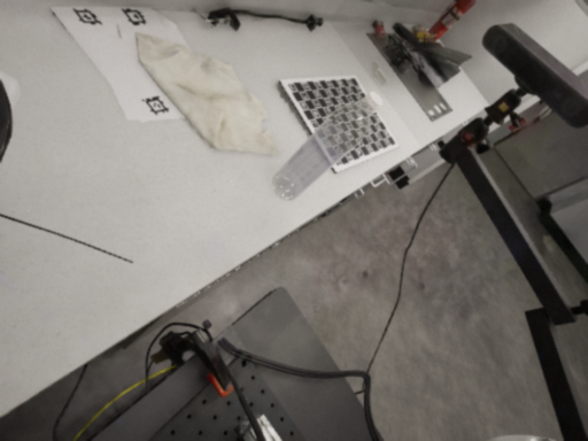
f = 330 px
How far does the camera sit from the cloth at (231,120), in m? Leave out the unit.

0.728

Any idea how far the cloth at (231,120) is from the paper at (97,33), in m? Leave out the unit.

0.301

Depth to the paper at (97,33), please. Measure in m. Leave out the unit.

0.652

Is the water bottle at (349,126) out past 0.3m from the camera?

Yep

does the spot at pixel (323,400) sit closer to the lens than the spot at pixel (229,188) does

Yep

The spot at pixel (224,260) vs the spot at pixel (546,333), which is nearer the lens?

spot at pixel (546,333)

